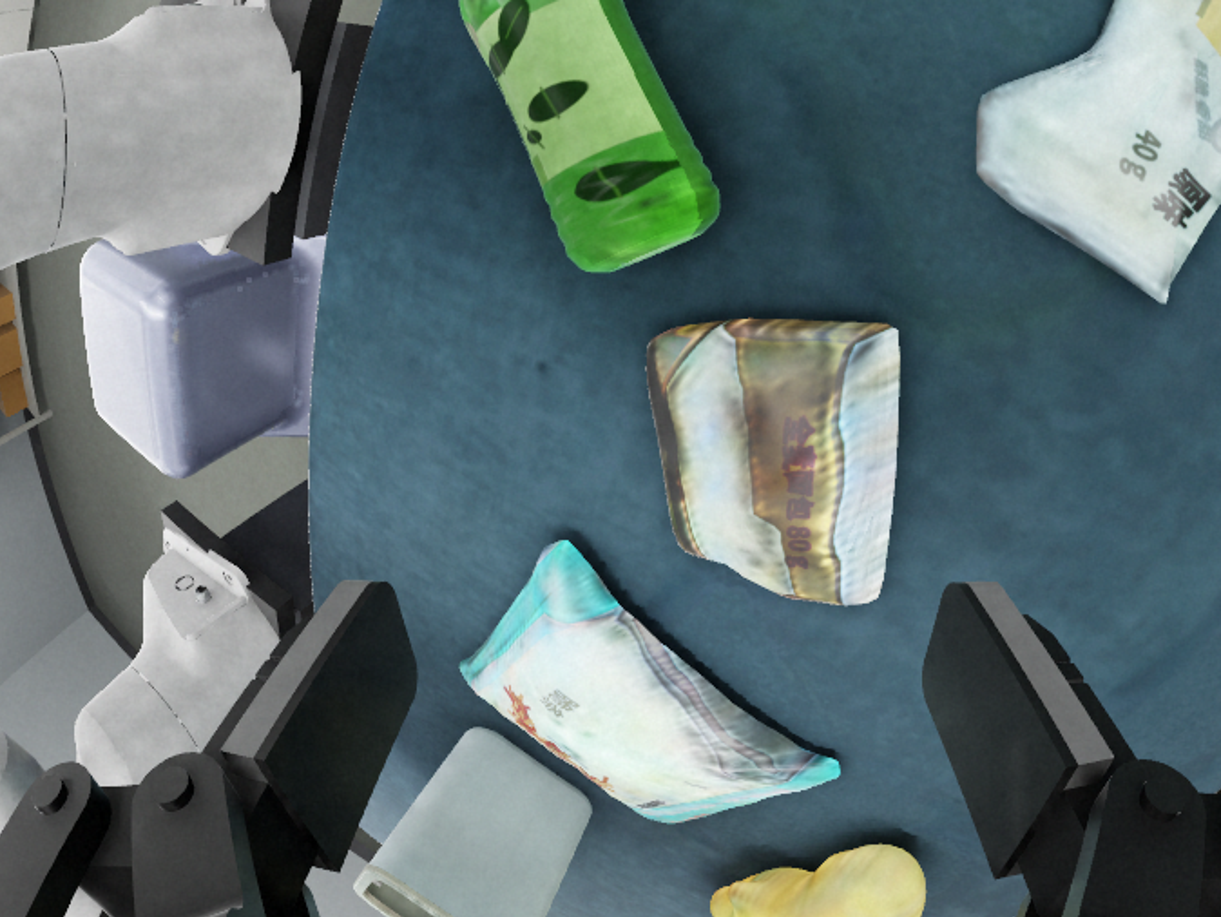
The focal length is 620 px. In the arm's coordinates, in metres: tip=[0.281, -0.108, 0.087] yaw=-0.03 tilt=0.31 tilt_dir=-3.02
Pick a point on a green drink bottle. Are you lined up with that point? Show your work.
Green drink bottle: pixel (553, 86)
Spot straight below the gripper: (812, 340)
Offset right in the picture: about -0.090 m
Offset up in the picture: about 0.099 m
Picture right, in the arm's axes = (cos(yaw), sin(yaw)) = (cos(-0.03), sin(-0.03)) = (1.000, -0.030)
Picture up, in the arm's axes = (-sin(yaw), cos(yaw)) = (0.030, 1.000)
Move = offset right * picture right + offset up * picture up = -0.090 * (1.000, -0.030) + 0.099 * (0.030, 1.000) = (-0.087, 0.102) m
Target = tip + move = (0.281, -0.108) + (-0.087, 0.102) = (0.194, -0.006) m
Distance to move = sqrt((-0.087)^2 + 0.102^2) = 0.134 m
Lined up (within 0.02 m)? 0.134 >= 0.02, so no
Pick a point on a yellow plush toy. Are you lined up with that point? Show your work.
Yellow plush toy: pixel (872, 894)
Spot straight below the gripper: (812, 340)
Offset right in the picture: about 0.094 m
Offset up in the picture: about -0.337 m
Picture right, in the arm's axes = (cos(yaw), sin(yaw)) = (cos(-0.03), sin(-0.03)) = (1.000, -0.030)
Picture up, in the arm's axes = (-sin(yaw), cos(yaw)) = (0.030, 1.000)
Move = offset right * picture right + offset up * picture up = 0.094 * (1.000, -0.030) + (-0.337) * (0.030, 1.000) = (0.084, -0.340) m
Target = tip + move = (0.281, -0.108) + (0.084, -0.340) = (0.365, -0.448) m
Distance to move = sqrt(0.084^2 + (-0.340)^2) = 0.350 m
Lined up (within 0.02 m)? 0.350 >= 0.02, so no
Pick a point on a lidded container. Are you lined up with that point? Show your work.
Lidded container: pixel (484, 800)
Spot straight below the gripper: (812, 340)
Offset right in the picture: about -0.202 m
Offset up in the picture: about -0.353 m
Picture right, in the arm's axes = (cos(yaw), sin(yaw)) = (cos(-0.03), sin(-0.03)) = (1.000, -0.030)
Picture up, in the arm's axes = (-sin(yaw), cos(yaw)) = (0.030, 1.000)
Move = offset right * picture right + offset up * picture up = -0.202 * (1.000, -0.030) + (-0.353) * (0.030, 1.000) = (-0.213, -0.347) m
Target = tip + move = (0.281, -0.108) + (-0.213, -0.347) = (0.068, -0.455) m
Distance to move = sqrt((-0.213)^2 + (-0.347)^2) = 0.407 m
Lined up (within 0.02 m)? 0.407 >= 0.02, so no
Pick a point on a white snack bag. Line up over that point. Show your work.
White snack bag: pixel (1198, 133)
Spot straight below the gripper: (812, 340)
Offset right in the picture: about 0.151 m
Offset up in the picture: about 0.114 m
Picture right, in the arm's axes = (cos(yaw), sin(yaw)) = (cos(-0.03), sin(-0.03)) = (1.000, -0.030)
Picture up, in the arm's axes = (-sin(yaw), cos(yaw)) = (0.030, 1.000)
Move = offset right * picture right + offset up * picture up = 0.151 * (1.000, -0.030) + 0.114 * (0.030, 1.000) = (0.154, 0.109) m
Target = tip + move = (0.281, -0.108) + (0.154, 0.109) = (0.435, 0.001) m
Distance to move = sqrt(0.154^2 + 0.109^2) = 0.189 m
Lined up before moving (within 0.02 m)? 0.189 >= 0.02, so no
